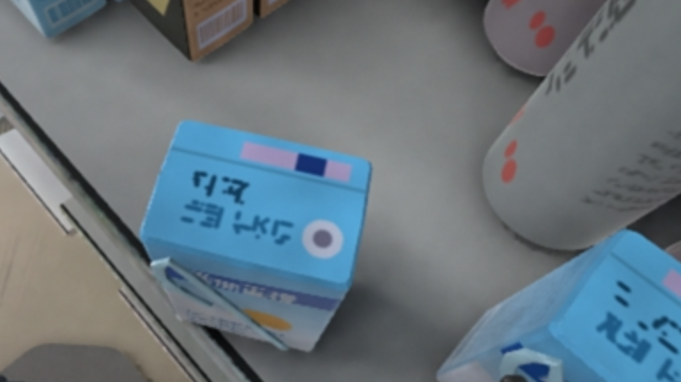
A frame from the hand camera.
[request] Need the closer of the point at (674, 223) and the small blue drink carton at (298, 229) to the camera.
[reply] small blue drink carton at (298, 229)
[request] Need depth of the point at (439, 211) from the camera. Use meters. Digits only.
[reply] 0.24
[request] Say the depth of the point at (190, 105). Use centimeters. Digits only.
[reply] 24
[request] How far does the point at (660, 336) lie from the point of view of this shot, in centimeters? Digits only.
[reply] 13
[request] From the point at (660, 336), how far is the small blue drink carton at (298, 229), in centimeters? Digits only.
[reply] 8
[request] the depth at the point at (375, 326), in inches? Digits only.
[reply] 8
